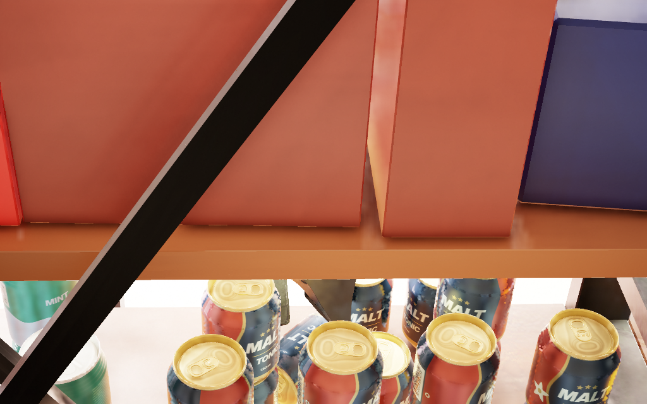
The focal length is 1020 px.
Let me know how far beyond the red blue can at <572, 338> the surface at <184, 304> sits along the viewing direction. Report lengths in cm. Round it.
171 centimeters
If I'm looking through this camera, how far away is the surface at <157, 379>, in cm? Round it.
97 centimeters
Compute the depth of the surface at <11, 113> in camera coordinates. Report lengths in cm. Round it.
56 centimeters
